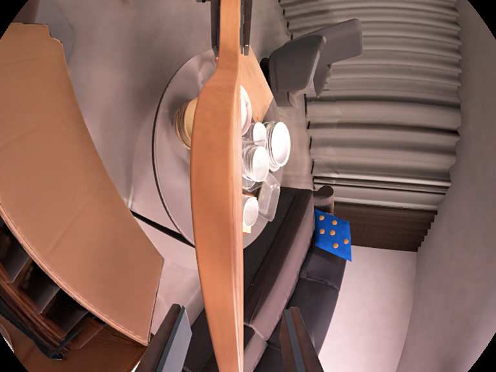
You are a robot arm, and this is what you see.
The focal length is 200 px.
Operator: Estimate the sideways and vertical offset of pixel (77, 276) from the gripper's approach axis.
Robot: It's 6.2 in left and 1.1 in down.
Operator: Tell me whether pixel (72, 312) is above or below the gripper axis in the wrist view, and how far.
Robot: Looks like 4.2 in down.
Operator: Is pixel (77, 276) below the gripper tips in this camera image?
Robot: No.
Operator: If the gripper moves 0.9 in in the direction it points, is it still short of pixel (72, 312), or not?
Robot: Yes.
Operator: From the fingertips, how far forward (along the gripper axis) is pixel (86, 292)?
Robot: Roughly 1.7 in ahead of the tips.
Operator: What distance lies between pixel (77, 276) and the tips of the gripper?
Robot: Around 6.5 in to pixel (77, 276).
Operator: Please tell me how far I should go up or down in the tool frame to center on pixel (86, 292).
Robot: Shift 1.8 in down.
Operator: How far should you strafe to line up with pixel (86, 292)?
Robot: 6.0 in left.
